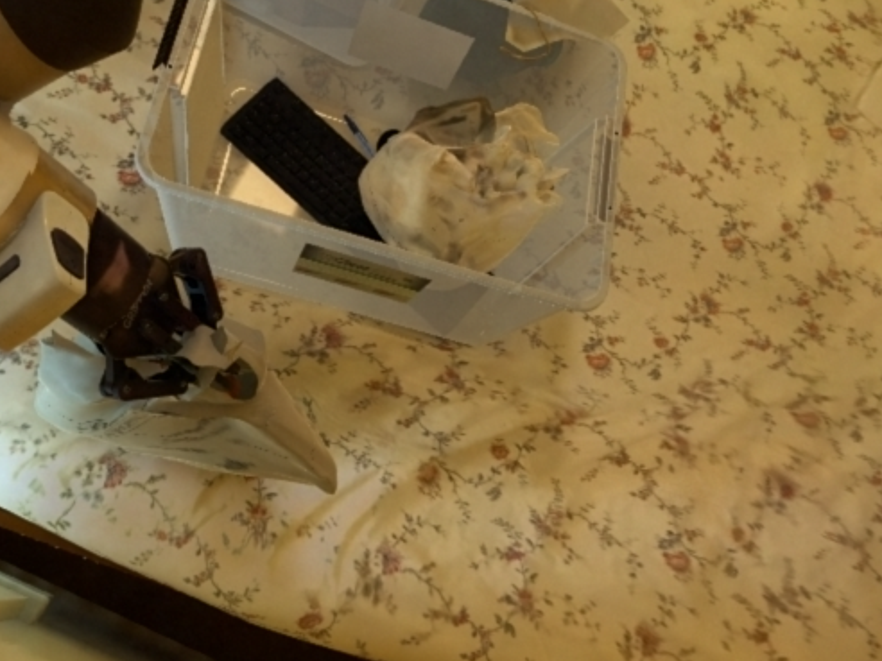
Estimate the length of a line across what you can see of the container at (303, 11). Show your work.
Actual size ~ 55.2 cm
Edges: (153, 64), (614, 218)
Size in the image = sqrt((614 - 153)**2 + (218 - 64)**2) = 486 px
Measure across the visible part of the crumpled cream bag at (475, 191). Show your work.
Actual size ~ 23.3 cm
Edges: (412, 119), (521, 243)
Size in the image = sqrt((521 - 412)**2 + (243 - 119)**2) = 165 px
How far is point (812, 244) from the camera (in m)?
1.202
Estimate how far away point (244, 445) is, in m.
0.733
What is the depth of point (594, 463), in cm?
100.4
